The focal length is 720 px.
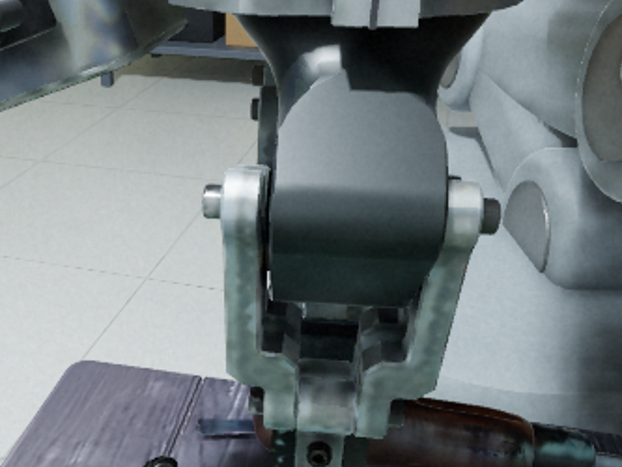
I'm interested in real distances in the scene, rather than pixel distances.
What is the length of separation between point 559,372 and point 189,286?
2.216ft

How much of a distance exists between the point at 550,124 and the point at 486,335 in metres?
0.24

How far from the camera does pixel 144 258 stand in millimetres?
1174

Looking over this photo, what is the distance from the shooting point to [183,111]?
1.92m

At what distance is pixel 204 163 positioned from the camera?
5.180ft

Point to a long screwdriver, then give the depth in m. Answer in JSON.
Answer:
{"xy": [494, 441], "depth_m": 0.248}

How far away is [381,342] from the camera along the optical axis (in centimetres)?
12.7

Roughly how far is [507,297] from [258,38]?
20.16 inches

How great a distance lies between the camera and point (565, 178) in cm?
61.5

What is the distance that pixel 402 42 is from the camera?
11.1 cm

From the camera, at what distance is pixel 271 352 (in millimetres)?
124

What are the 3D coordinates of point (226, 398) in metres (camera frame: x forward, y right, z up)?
(0.292, -0.035, -0.069)

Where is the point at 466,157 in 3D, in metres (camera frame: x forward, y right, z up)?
(0.881, 0.176, 0.085)

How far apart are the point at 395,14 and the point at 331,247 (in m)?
0.03

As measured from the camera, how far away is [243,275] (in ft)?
0.37
